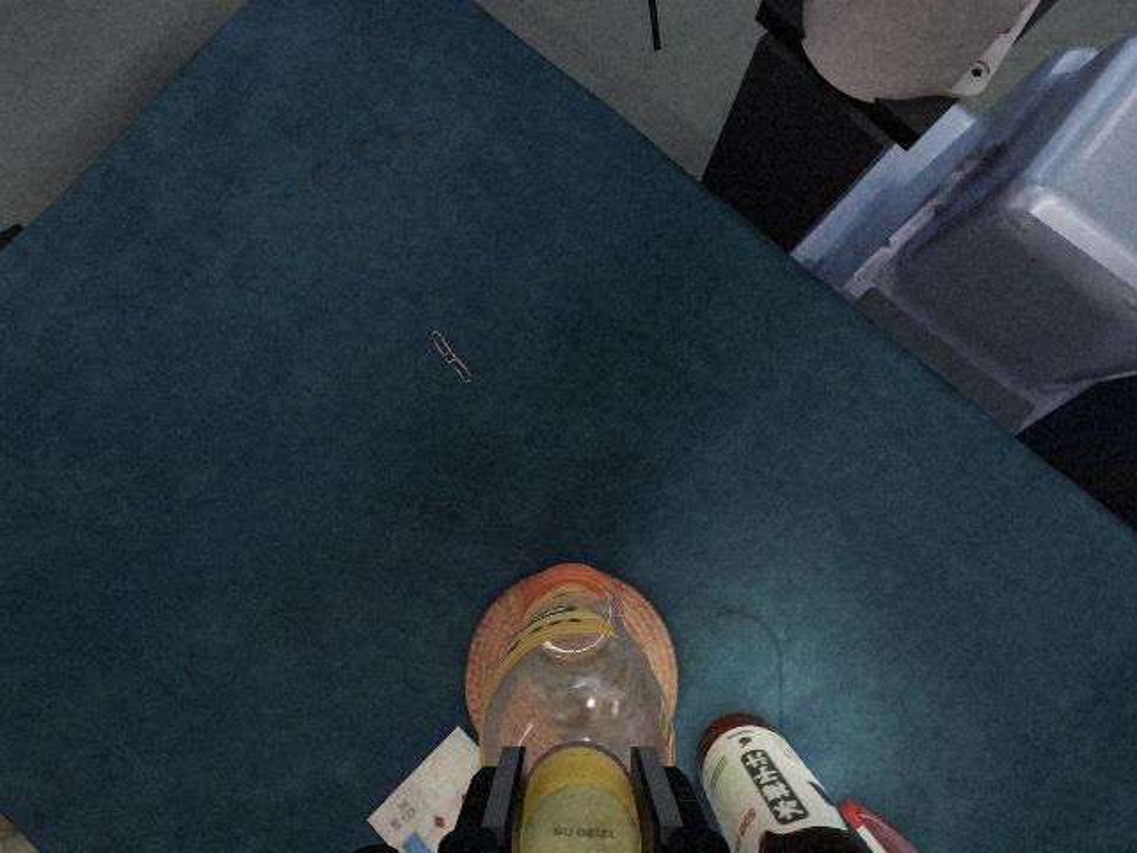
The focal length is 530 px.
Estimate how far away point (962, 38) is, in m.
0.374
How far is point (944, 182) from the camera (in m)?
0.517
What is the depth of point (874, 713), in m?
0.388
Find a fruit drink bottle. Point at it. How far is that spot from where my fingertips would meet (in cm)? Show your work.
Where the fingertips would meet: pixel (579, 794), depth ≈ 14.4 cm
Fruit drink bottle: pixel (571, 656), depth ≈ 17.5 cm
Forward = object depth - fingertip depth = 17.5 - 14.4 = 3.1 cm
Right of the fingertips ≈ -0.2 cm
Down from the fingertips ≈ -2.4 cm
Straight-line distance = √(forward² + right² + down²) = √(3.1² + (-0.2)² + (-2.4)²) = 3.9 cm
